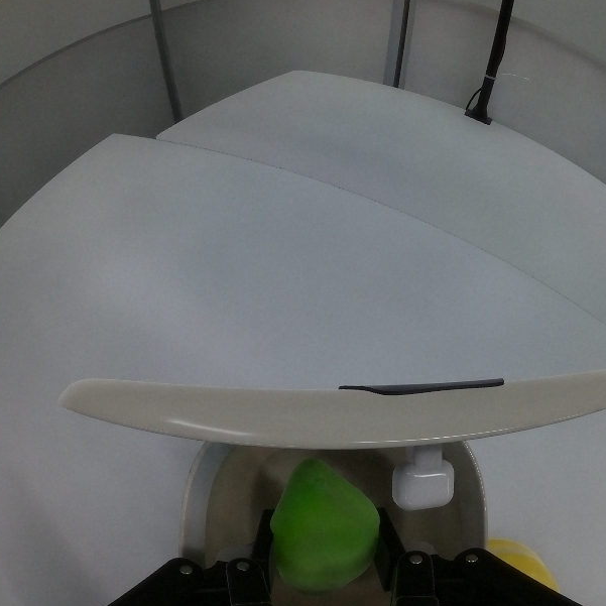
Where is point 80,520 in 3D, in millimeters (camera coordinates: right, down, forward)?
(-219, 210, 188)

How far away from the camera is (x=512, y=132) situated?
1.972 feet

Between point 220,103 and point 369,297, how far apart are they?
2.227 feet

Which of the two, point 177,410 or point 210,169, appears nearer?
point 177,410

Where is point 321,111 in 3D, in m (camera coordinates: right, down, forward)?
(0.039, -0.429, 0.592)

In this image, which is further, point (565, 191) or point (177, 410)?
point (565, 191)

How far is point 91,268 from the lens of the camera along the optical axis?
0.358m

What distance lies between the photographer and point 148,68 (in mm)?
934

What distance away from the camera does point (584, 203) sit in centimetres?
44.1

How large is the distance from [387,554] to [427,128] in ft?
2.328

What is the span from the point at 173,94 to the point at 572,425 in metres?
1.730

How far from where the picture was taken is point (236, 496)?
170 millimetres

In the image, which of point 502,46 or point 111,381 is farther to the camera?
point 502,46

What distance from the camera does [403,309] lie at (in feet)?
1.007

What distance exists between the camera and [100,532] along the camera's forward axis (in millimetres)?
184

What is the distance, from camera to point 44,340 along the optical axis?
297 millimetres

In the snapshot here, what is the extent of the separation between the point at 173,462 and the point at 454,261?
37.3 cm
